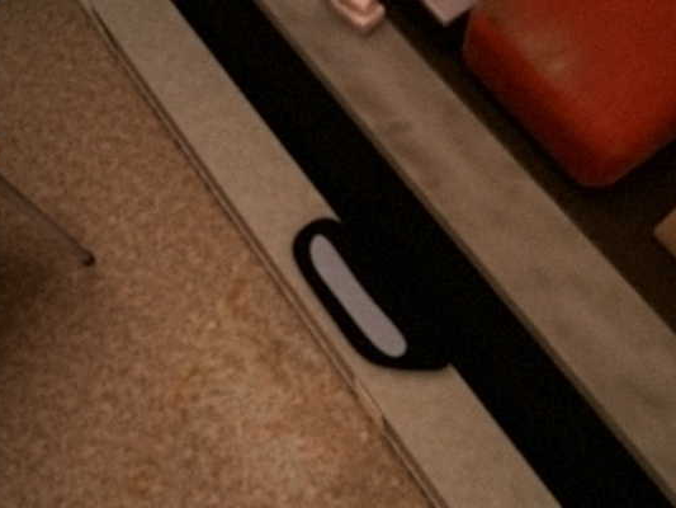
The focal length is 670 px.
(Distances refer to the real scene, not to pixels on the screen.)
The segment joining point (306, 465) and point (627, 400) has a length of 87.9 cm.
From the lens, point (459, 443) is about 81.5 cm away.
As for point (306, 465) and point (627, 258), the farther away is point (306, 465).
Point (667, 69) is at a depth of 42.8 cm.
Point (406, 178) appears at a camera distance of 49.3 cm.
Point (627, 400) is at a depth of 42.1 cm.
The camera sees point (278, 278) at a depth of 100.7 cm.
